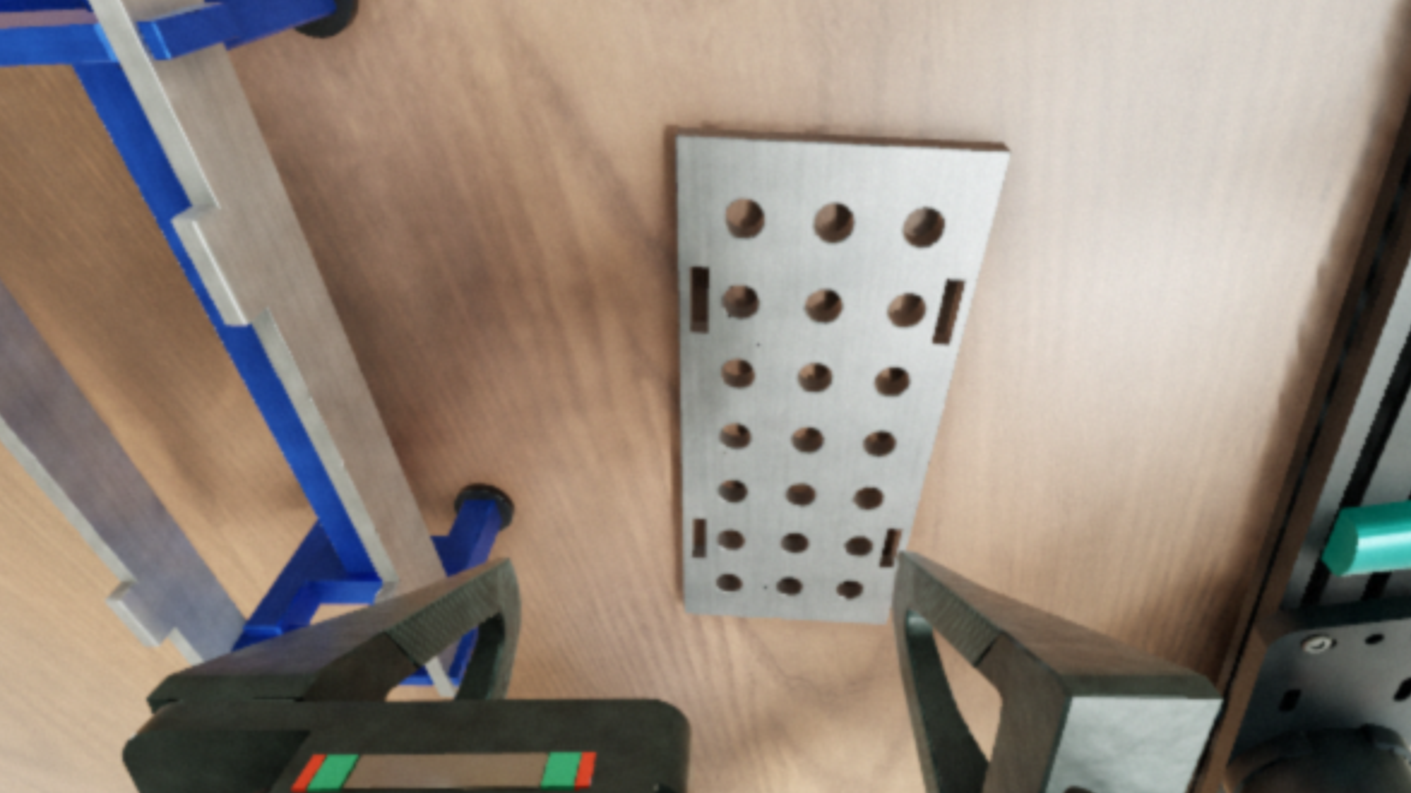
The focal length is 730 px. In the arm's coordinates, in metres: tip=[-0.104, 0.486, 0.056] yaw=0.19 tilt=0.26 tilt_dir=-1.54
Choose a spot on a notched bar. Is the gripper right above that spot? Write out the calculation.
Notched bar: pixel (147, 568)
Where the gripper would land: (723, 406)
Offset right in the picture ≈ -0.152 m
Offset up in the picture ≈ -0.012 m
Picture right, in the arm's axes = (cos(yaw), sin(yaw)) = (cos(0.19), sin(0.19)) = (0.982, 0.189)
Picture up, in the arm's axes = (-sin(yaw), cos(yaw)) = (-0.189, 0.982)
Move = offset right × picture right + offset up × picture up = -0.152 × (0.982, 0.189) + (-0.012) × (-0.189, 0.982) = (-0.147, -0.041) m
Target = tip + move = (-0.104, 0.486) + (-0.147, -0.041) = (-0.251, 0.445) m
Distance to move = √((-0.147)² + (-0.041)²) = 0.153 m
Lined up (within 0.02 m)? 0.153 ≥ 0.02, so no
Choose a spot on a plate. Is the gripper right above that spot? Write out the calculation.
Plate: pixel (921, 265)
Where the gripper would land: (723, 406)
Offset right in the picture ≈ 0.055 m
Offset up in the picture ≈ 0.048 m
Picture right, in the arm's axes = (cos(yaw), sin(yaw)) = (cos(0.19), sin(0.19)) = (0.982, 0.189)
Picture up, in the arm's axes = (-sin(yaw), cos(yaw)) = (-0.189, 0.982)
Move = offset right × picture right + offset up × picture up = 0.055 × (0.982, 0.189) + 0.048 × (-0.189, 0.982) = (0.045, 0.058) m
Target = tip + move = (-0.104, 0.486) + (0.045, 0.058) = (-0.059, 0.544) m
Distance to move = √(0.045² + 0.058²) = 0.073 m
Lined up (within 0.02 m)? 0.073 ≥ 0.02, so no
